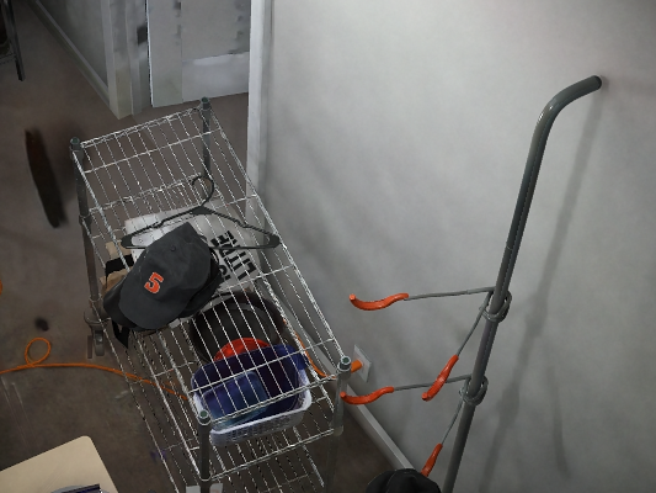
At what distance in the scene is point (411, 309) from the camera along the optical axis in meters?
3.99

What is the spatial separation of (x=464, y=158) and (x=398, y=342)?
94.4 centimetres

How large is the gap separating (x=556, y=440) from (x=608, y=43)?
1238 millimetres

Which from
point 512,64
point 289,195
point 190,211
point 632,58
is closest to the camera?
point 632,58

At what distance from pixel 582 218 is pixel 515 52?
371mm

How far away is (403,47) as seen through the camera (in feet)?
11.04

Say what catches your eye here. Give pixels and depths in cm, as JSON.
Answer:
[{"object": "white basket", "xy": [216, 438], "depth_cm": 378.2}, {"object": "clothes hanger", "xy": [127, 244], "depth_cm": 379.7}, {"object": "dark gray baseball cap", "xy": [182, 259], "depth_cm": 360.3}, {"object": "gray rod", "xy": [505, 271], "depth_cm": 312.0}]

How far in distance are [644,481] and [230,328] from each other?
1.24m

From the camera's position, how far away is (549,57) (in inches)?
113.51

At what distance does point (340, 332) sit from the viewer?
4516 millimetres

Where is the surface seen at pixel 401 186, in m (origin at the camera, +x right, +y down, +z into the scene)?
(0.184, -0.149, 3.698)

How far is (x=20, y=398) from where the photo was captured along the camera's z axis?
465.4 cm

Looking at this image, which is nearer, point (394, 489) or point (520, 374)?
point (394, 489)

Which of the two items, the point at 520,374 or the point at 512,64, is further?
the point at 520,374

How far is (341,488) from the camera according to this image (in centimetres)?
453.9

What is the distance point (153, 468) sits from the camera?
4540 mm

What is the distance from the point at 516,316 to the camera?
137.62 inches

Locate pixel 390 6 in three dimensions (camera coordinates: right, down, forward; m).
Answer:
(0.141, -0.537, 3.327)
